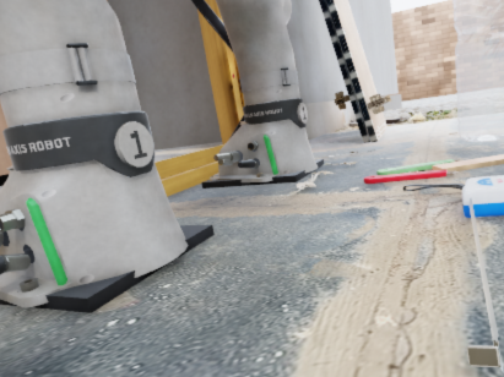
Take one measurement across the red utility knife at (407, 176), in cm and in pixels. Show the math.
Actual span ≈ 13.5 cm
Edge pixels: (364, 180), (458, 172)
Span in the image = √((458 - 364)² + (180 - 172)²) = 94 px
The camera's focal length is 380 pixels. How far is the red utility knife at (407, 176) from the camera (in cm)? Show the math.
Depth = focal length · actual span / span in the image = 380 · 13.5 / 94 = 54.6 cm
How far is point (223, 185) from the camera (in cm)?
74.2
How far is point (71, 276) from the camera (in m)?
0.313
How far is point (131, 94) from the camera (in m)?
0.348
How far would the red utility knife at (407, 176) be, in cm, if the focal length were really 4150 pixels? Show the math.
Depth = focal length · actual span / span in the image = 4150 · 13.5 / 94 = 596.0 cm
